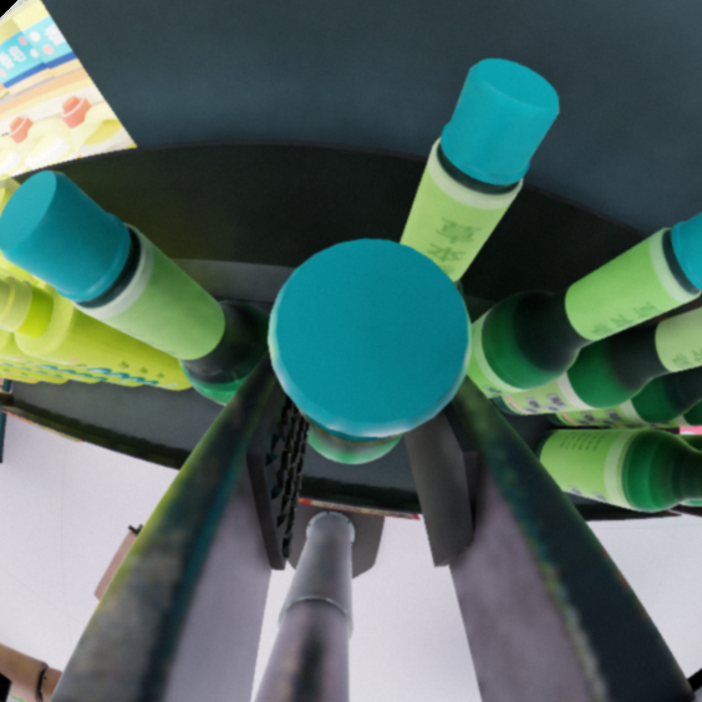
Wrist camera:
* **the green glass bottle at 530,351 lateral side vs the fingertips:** Right.
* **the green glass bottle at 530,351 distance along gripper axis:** 4.5 cm.
